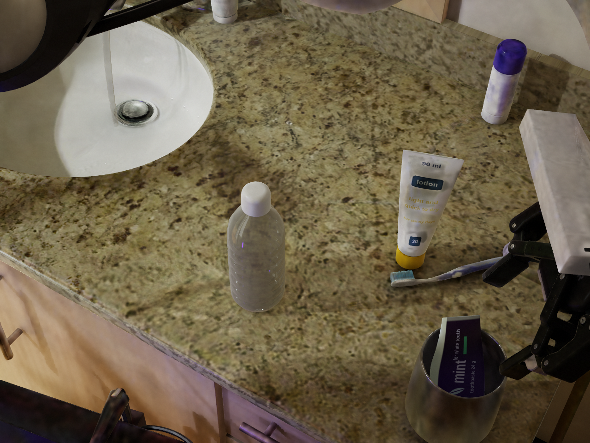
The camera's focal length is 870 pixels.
Which one is less deep in the scene, the white bottle near (495, 104) or the white tube near (427, 200)? Answer in a sentence. -> The closer one is the white tube.
Depth of the toothbrush near (395, 277) from the viewer? Answer in a sentence. -> It's 0.96 m away.
Compare the depth of the clear plastic bottle near (267, 264) and the surface at (189, 101). Which is farther? Tell me briefly. -> The surface at (189, 101), I'd say.
Estimate depth: the surface at (524, 439). Tell me briefly. -> 0.84 m from the camera.
Depth reading at the surface at (61, 66)? Tell me briefly. -> 1.38 m or so.
